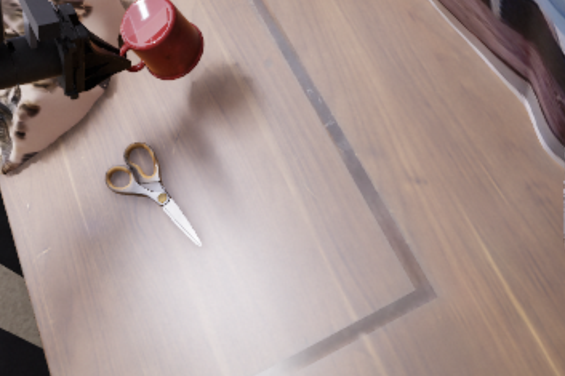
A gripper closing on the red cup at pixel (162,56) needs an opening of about 110 millimetres.
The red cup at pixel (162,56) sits 1040 millimetres from the camera.
